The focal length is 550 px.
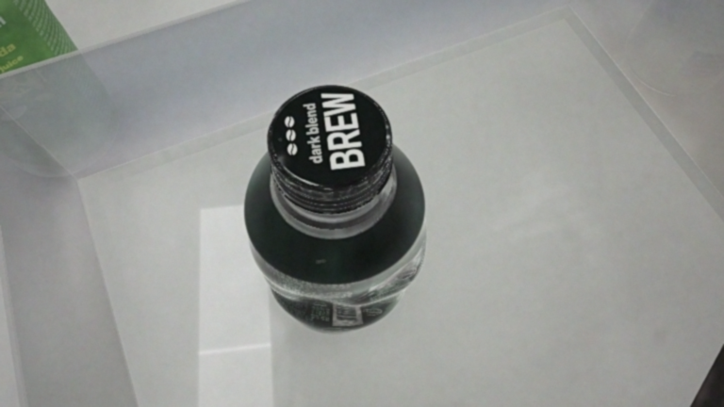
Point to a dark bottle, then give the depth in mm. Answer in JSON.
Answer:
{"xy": [322, 280], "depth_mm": 188}

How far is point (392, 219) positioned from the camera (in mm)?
187

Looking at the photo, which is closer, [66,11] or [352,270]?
[352,270]

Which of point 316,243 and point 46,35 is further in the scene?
point 46,35

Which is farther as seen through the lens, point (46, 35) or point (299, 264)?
point (46, 35)

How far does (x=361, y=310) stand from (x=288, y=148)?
10.2 cm

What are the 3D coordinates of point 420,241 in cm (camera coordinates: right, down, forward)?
(2.2, 1.4, 20.8)

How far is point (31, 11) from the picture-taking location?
23.3cm

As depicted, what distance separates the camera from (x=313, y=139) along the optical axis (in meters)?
0.161

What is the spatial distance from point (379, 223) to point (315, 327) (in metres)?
0.090

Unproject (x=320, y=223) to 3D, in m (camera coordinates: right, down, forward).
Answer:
(-0.013, 0.006, 0.177)

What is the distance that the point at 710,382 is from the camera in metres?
0.066

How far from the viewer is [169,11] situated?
363mm

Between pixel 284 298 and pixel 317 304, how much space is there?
1.6 centimetres

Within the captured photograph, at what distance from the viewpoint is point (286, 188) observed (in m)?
0.165

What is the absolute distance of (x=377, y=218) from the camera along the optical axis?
0.182 m

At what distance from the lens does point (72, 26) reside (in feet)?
1.174

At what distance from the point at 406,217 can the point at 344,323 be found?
77mm
